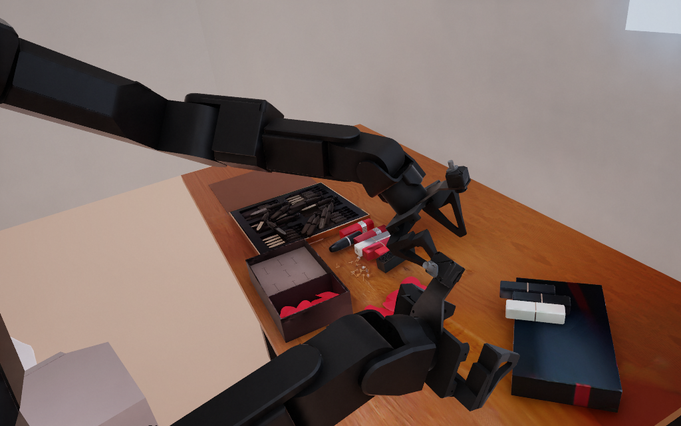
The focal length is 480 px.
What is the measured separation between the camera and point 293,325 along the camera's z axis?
2.431 ft

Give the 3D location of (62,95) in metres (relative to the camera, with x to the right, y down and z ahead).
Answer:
(-0.358, -0.151, 0.621)

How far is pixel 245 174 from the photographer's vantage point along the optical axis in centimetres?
135.4

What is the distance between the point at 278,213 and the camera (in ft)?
3.48

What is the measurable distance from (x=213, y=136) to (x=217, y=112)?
0.04m

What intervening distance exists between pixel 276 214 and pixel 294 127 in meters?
0.35

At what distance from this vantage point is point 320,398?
16.82 inches

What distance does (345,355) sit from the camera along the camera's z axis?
44.3 centimetres

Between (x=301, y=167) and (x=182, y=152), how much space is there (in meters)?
0.19

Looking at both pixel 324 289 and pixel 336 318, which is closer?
pixel 336 318

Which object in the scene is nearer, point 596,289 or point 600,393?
point 600,393

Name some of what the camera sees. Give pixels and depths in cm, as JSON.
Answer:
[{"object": "dark gift box", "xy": [592, 379], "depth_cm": 57.7}, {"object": "black square lipstick", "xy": [543, 289], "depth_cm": 69.8}, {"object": "open dark brown box", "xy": [292, 325], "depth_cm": 74.0}, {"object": "white square lipstick", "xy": [556, 317], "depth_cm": 65.6}]

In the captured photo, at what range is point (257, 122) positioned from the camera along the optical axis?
0.75 meters

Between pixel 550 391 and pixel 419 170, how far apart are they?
0.34 metres

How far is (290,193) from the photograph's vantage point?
117.3 cm

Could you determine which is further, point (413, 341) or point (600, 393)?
point (600, 393)

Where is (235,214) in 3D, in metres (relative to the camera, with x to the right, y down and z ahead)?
(-0.241, 0.004, 1.110)

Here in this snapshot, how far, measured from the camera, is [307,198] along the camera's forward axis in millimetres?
1132
